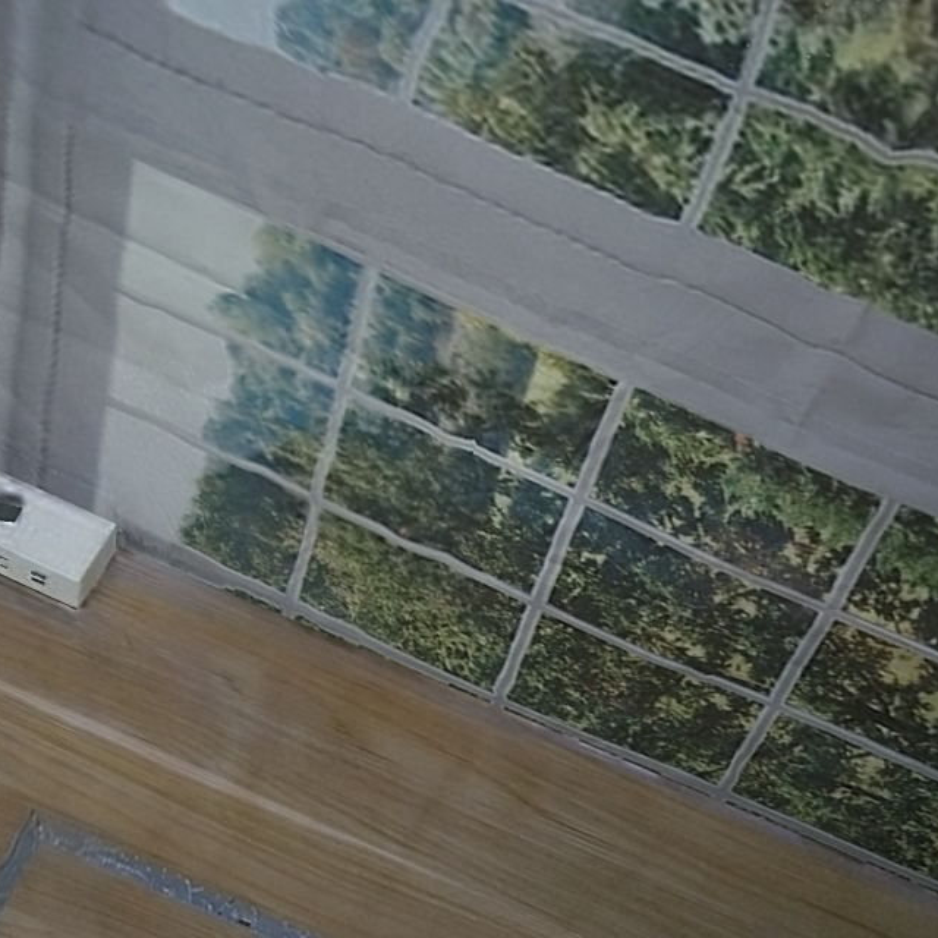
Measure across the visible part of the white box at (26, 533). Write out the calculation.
Actual size ≈ 8.1 cm
Edges: (6, 577), (45, 492)
Size in the image = √((45 - 6)² + (577 - 492)²) = 94 px
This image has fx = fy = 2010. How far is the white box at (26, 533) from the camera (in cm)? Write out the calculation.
Distance from the camera = focal length × actual size / size in the image = 2010 × 8.1 / 94 = 173.2 cm
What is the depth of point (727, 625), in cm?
154.2
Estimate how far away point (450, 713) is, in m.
1.72
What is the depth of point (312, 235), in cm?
147.3
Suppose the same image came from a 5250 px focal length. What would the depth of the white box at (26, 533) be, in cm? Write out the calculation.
Distance from the camera = focal length × actual size / size in the image = 5250 × 8.1 / 94 = 452.4 cm
